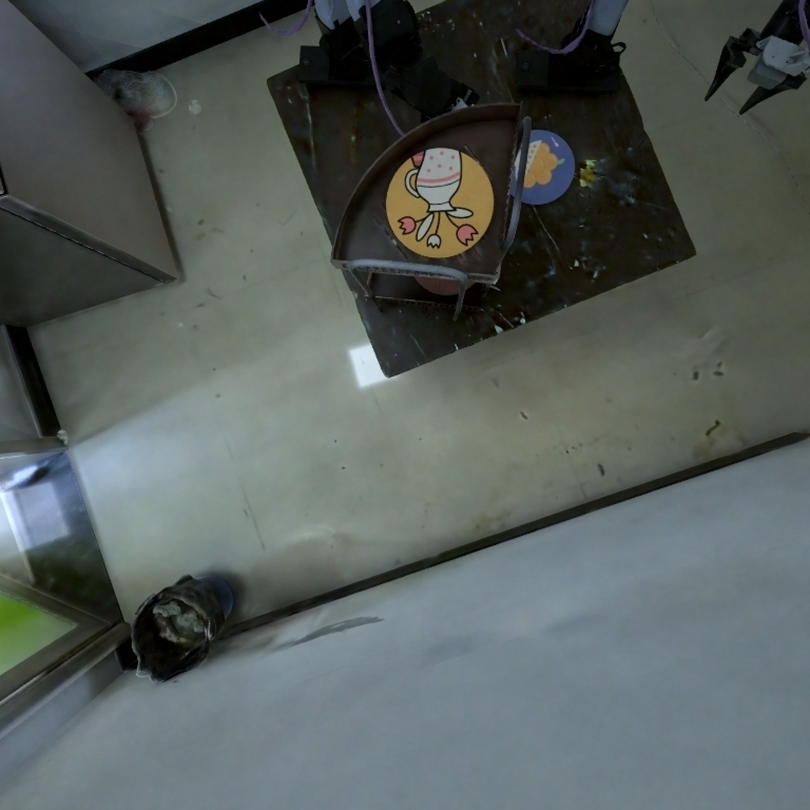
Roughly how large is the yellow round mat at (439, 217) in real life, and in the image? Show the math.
Actual size ≈ 16.1 cm
Opposite edges: (439, 147), (439, 258)
Size in the image = 258 - 147 = 111 px
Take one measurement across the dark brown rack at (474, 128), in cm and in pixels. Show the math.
Actual size ≈ 24.2 cm
Opposite edges: (352, 193), (518, 216)
Size in the image = √((518 - 352)² + (216 - 193)²) = 168 px
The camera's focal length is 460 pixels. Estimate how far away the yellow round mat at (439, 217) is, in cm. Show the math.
Distance from the camera = focal length · actual size / size in the image = 460 · 16.1 / 111 = 66.7 cm
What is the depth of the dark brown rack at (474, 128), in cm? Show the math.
Distance from the camera = focal length · actual size / size in the image = 460 · 24.2 / 168 = 66.3 cm
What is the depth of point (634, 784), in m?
0.593
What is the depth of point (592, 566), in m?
1.207
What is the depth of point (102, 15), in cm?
150.6
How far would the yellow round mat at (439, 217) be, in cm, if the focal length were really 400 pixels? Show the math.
Distance from the camera = focal length · actual size / size in the image = 400 · 16.1 / 111 = 58.0 cm
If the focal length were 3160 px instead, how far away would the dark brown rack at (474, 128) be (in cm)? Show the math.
Distance from the camera = focal length · actual size / size in the image = 3160 · 24.2 / 168 = 455.2 cm
